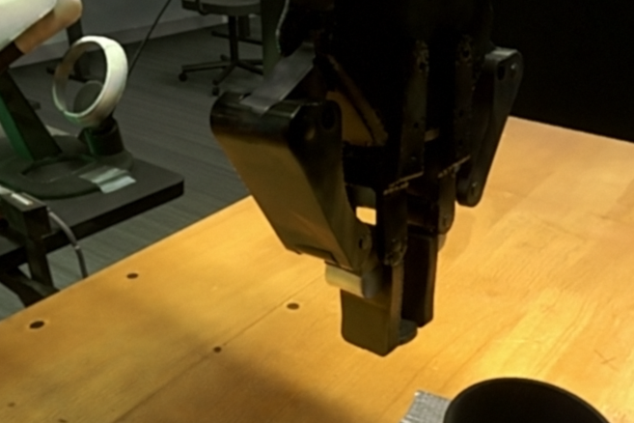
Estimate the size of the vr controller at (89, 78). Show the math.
Actual size ≈ 9.0 cm
Edges: (77, 125), (101, 37)
Size in the image = √((101 − 77)² + (125 − 37)²) = 91 px
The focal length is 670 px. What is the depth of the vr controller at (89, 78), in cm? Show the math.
Depth = focal length × actual size ÷ size in the image = 670 × 9.0 ÷ 91 = 66.3 cm
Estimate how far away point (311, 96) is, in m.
0.175
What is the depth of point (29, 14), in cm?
57.4
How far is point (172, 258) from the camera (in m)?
0.540
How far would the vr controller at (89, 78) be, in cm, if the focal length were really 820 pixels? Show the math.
Depth = focal length × actual size ÷ size in the image = 820 × 9.0 ÷ 91 = 81.1 cm
